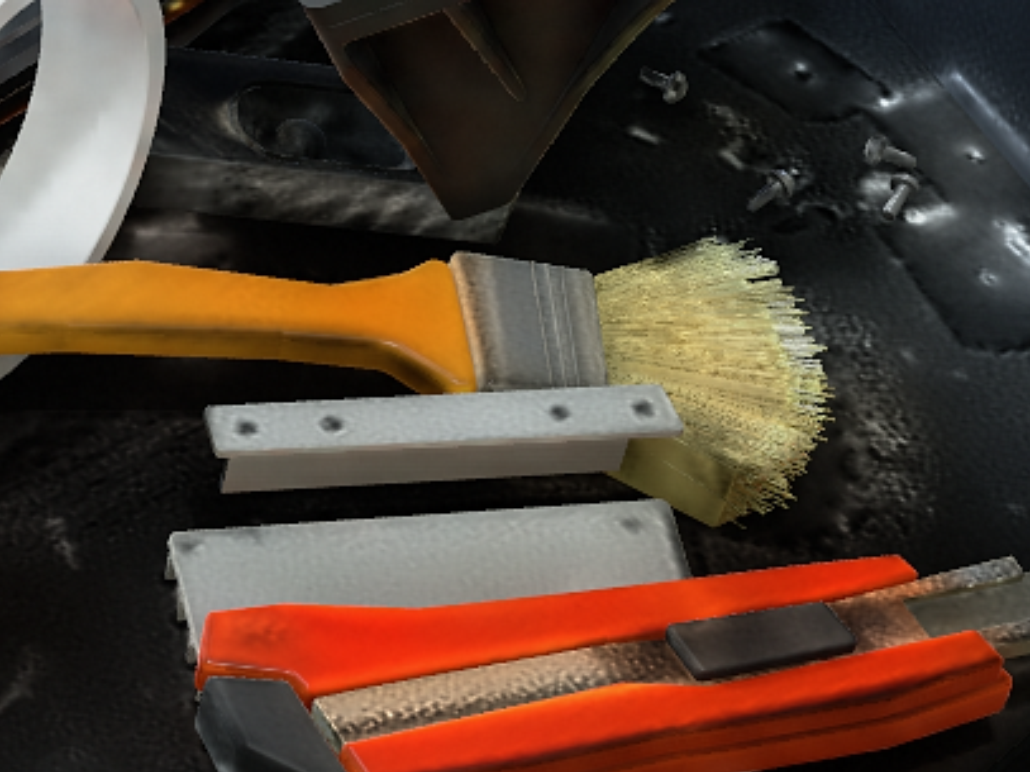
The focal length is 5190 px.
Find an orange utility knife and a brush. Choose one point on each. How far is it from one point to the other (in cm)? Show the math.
Orange utility knife: at (515, 717), depth ≈ 89.5 cm
Brush: at (646, 325), depth ≈ 96.9 cm
Gap in the image plane ≈ 7.5 cm
Depth gap = 96.9 − 89.5 = 7.4 cm
Distance = √(gap in the image plane² + depth gap²) = √(7.5² + 7.4²) = 10.5 cm
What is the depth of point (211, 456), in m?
0.956
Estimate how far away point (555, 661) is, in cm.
90.8
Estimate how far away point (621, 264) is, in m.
1.008
